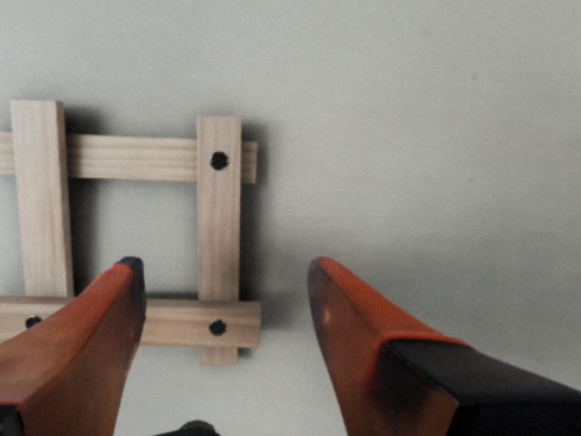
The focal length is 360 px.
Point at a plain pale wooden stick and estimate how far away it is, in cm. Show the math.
Position in the image: (46, 265)
Edge pixels: (36, 99), (47, 296)
Size in pixels = √((47 - 36)² + (296 - 99)²) = 197 px
Actual size ≈ 8.0 cm
Depth = focal length × actual size / size in pixels = 360 × 8.0 / 197 = 14.6 cm
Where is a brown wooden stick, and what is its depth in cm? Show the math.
Position in the image: (169, 322)
Edge pixels: (199, 346), (200, 300)
Size in pixels = √((200 - 199)² + (346 - 300)²) = 46 px
Actual size ≈ 1.9 cm
Depth = focal length × actual size / size in pixels = 360 × 1.9 / 46 = 14.9 cm
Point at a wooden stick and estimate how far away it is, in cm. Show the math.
Position in the image: (218, 227)
Edge pixels: (219, 115), (219, 300)
Size in pixels = 300 - 115 = 185 px
Actual size ≈ 7.7 cm
Depth = focal length × actual size / size in pixels = 360 × 7.7 / 185 = 15.0 cm
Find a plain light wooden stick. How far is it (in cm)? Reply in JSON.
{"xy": [90, 164], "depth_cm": 15.0}
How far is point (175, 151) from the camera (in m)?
0.151
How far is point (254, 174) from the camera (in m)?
0.154
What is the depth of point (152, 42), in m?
0.153
